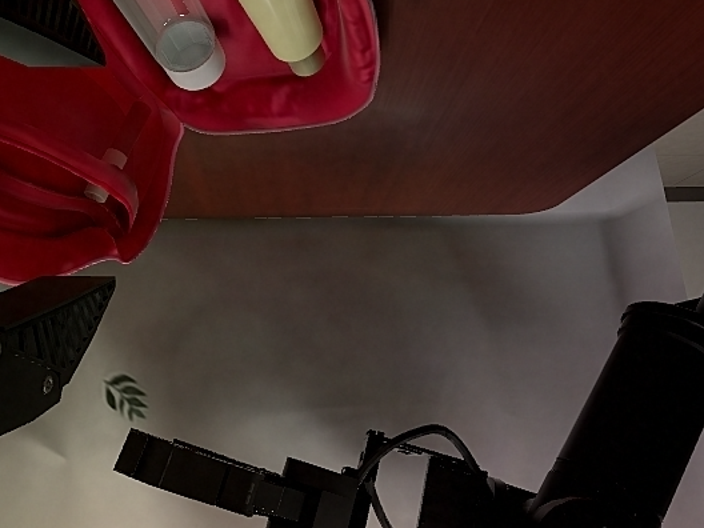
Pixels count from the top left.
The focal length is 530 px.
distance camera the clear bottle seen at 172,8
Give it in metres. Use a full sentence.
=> The camera sees the clear bottle seen at 172,8 at a depth of 0.238 m.
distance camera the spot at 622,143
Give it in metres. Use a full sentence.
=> The camera sees the spot at 622,143 at a depth of 0.503 m.
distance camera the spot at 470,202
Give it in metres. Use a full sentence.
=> The camera sees the spot at 470,202 at a depth of 0.639 m.
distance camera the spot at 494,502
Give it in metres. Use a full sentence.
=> The camera sees the spot at 494,502 at a depth of 0.386 m.
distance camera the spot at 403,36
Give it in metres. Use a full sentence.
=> The camera sees the spot at 403,36 at a depth of 0.327 m.
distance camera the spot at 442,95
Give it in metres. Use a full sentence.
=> The camera sees the spot at 442,95 at a depth of 0.398 m.
